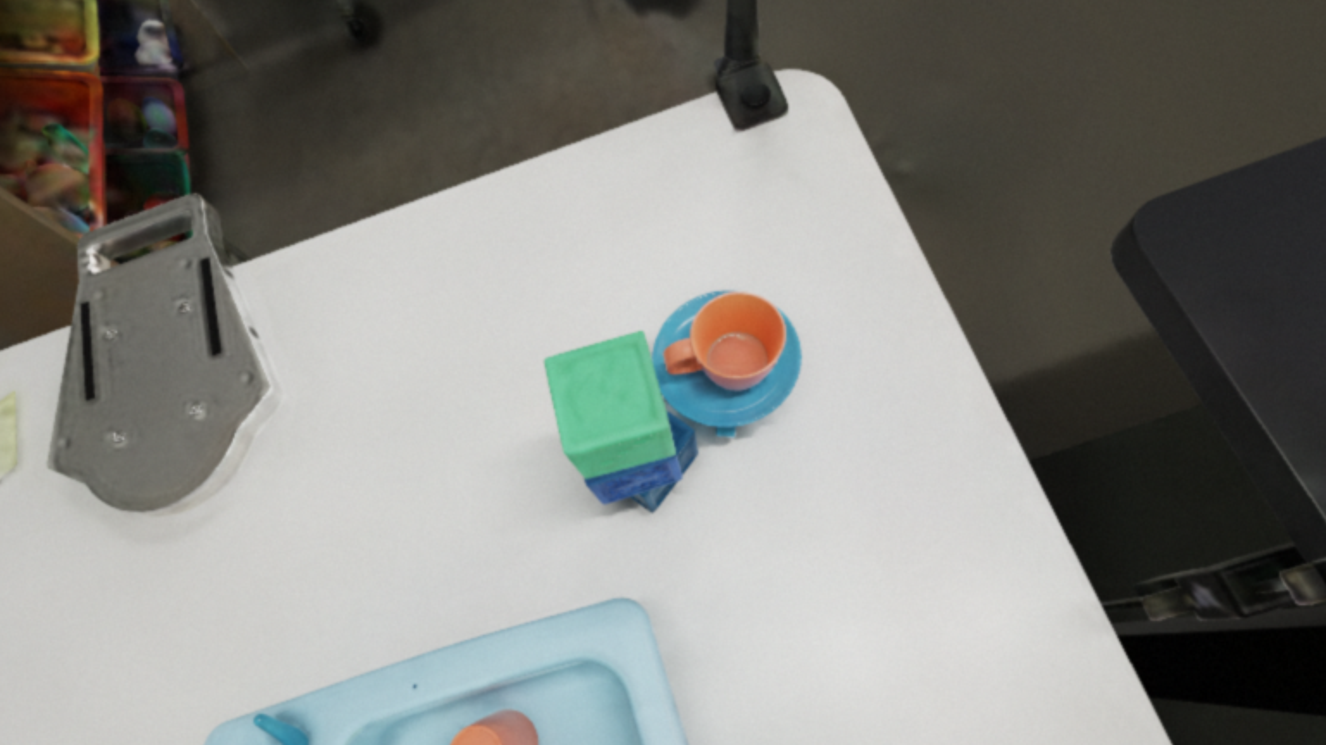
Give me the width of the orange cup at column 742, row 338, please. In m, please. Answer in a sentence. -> It measures about 0.058 m.
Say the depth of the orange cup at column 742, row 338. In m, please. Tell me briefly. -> Maybe 0.466 m.
